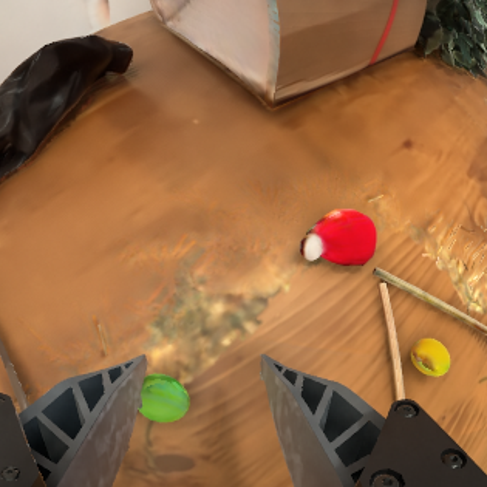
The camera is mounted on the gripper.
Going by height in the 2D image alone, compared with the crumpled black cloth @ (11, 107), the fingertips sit lower.
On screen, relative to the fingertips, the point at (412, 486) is lower.
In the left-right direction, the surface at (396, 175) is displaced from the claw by 6.0 in right.
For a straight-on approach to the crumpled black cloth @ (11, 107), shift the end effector 6.0 in left and 5.9 in up.
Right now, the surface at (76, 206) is 5.8 in from the gripper tips.
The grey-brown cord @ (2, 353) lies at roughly 6.0 in from the camera.
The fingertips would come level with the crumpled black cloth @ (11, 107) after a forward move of 3.8 in.
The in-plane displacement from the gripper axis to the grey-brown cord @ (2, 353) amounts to 5.0 in left and 0.8 in down.
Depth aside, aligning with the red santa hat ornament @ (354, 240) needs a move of 3.4 in right and 1.8 in up.
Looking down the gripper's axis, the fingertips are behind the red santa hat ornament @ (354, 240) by 2.3 in.
